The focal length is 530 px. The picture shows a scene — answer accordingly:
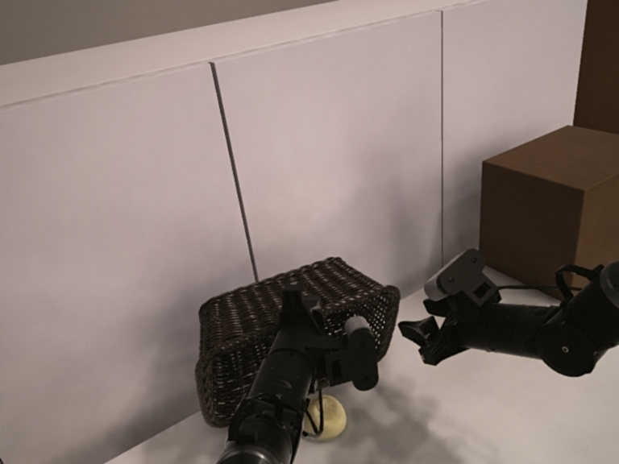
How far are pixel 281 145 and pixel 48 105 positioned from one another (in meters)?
0.325

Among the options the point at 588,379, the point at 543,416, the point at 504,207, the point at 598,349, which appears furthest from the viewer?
the point at 504,207

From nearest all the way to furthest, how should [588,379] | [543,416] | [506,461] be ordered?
[506,461] < [543,416] < [588,379]

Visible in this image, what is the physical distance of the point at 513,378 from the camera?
78.8cm

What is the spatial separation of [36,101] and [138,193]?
16.3 centimetres

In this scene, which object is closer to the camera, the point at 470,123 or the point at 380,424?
the point at 380,424

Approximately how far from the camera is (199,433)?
0.766 m

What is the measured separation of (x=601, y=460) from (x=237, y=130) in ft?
2.106

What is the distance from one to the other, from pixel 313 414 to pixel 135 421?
0.302 m

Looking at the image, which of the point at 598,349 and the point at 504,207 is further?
the point at 504,207

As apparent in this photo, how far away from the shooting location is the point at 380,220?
0.982m

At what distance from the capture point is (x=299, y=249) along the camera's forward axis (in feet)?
2.941

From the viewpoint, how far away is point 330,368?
561 mm

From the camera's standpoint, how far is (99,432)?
80.0 centimetres

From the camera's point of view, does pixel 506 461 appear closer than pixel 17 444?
Yes

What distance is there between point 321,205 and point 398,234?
208mm

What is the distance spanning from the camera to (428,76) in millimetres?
926

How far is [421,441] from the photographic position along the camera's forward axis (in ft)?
2.328

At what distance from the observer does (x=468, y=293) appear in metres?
0.587

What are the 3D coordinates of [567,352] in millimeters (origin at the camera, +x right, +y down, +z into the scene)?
(249, 116, 510)

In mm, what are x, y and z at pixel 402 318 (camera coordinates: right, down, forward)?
(166, 155, 942)

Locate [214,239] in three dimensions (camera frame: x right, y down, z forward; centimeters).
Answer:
(-14.3, 1.2, 79.8)

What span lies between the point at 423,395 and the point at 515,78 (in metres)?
0.663
